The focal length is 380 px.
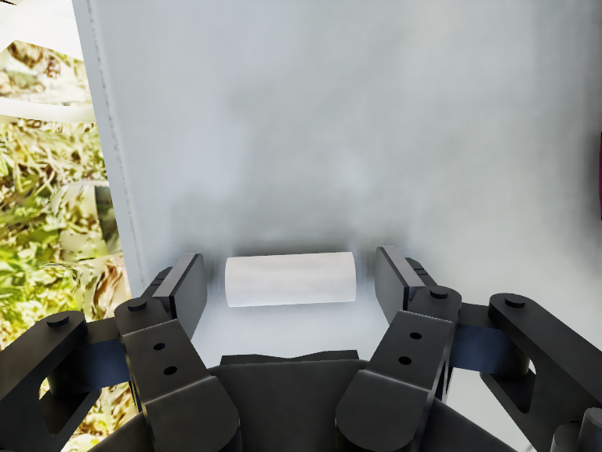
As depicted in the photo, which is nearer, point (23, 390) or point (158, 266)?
point (23, 390)

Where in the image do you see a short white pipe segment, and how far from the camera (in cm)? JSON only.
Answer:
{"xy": [340, 279], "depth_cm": 13.9}

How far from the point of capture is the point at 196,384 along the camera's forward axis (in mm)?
66

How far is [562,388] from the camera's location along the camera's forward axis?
0.253 ft

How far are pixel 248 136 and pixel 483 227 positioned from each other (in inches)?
3.95

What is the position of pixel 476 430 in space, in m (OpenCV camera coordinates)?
(0.030, 0.035, 0.065)

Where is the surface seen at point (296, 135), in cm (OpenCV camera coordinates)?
(-0.2, -3.4, 14.1)

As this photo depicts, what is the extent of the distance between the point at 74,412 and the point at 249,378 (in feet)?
0.169

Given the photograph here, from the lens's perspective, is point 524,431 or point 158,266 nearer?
point 524,431

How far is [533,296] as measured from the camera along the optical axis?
165 millimetres

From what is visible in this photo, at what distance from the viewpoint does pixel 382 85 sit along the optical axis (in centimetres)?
13.6

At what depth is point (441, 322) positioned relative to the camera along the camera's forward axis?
8.5cm

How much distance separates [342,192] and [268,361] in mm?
80

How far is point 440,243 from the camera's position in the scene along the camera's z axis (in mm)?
156

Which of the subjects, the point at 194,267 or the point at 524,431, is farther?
the point at 194,267

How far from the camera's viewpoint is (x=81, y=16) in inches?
4.99

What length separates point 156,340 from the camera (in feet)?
0.267

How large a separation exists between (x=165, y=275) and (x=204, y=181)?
0.124ft
